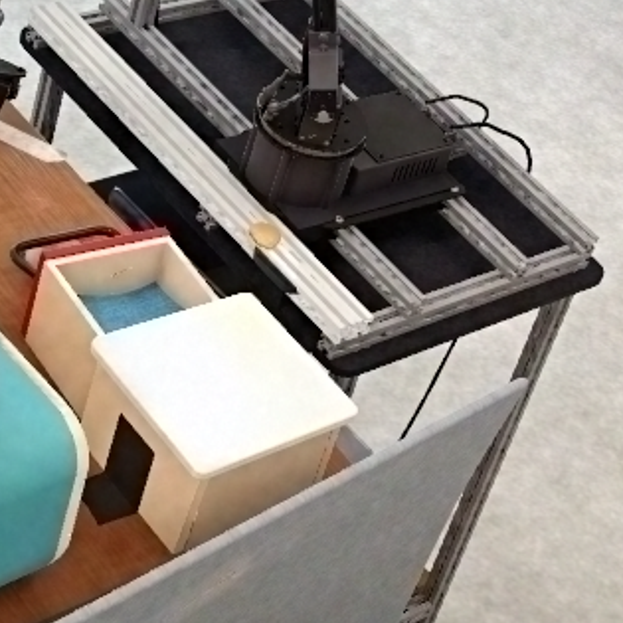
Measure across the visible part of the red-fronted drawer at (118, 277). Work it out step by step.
True span ≈ 13.8 cm
Edge pixels: (30, 345), (172, 238)
Span in the image = √((172 − 30)² + (345 − 238)²) = 178 px
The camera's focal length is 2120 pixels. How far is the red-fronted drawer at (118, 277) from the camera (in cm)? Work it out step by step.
Distance = focal length × true span / span in the image = 2120 × 13.8 / 178 = 164.4 cm
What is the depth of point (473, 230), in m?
1.975
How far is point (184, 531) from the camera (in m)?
1.542
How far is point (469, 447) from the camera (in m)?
1.628
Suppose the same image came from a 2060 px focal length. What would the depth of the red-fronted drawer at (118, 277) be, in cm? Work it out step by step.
Distance = focal length × true span / span in the image = 2060 × 13.8 / 178 = 159.7 cm
